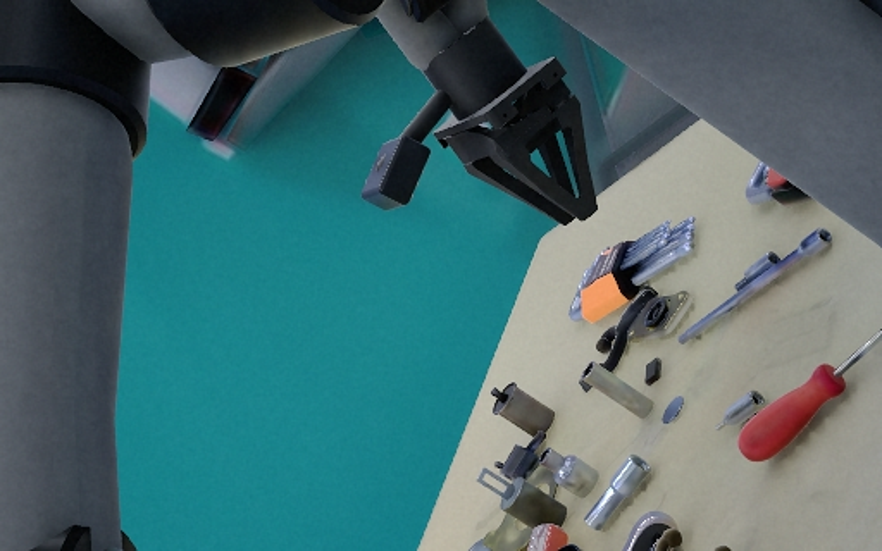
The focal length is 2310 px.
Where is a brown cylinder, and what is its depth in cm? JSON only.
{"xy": [524, 414], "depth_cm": 165.7}
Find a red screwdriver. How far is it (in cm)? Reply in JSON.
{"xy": [769, 441], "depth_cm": 130.2}
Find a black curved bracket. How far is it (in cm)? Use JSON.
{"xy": [603, 348], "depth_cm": 163.9}
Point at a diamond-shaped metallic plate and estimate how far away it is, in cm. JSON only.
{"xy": [662, 322], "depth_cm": 157.0}
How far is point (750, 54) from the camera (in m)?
0.914
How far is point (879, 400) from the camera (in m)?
1.251
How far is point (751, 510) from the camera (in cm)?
130.7
